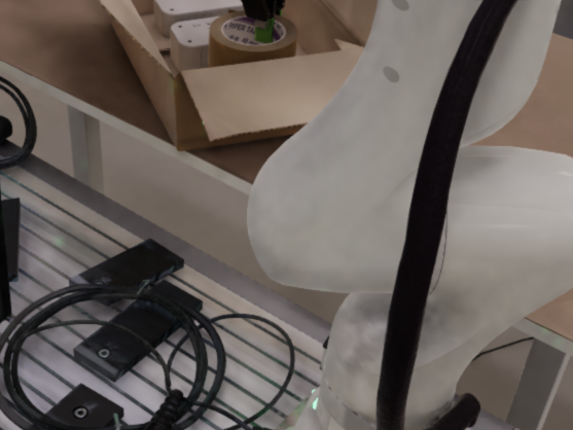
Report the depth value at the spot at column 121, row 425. 94.5cm from the camera.
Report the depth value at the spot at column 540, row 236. 62.8cm from the camera.
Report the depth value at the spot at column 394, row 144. 57.7cm from the camera.
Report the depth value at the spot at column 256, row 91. 101.5cm from the camera.
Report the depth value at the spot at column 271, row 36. 114.5cm from the camera.
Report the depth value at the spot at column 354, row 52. 108.5cm from the camera.
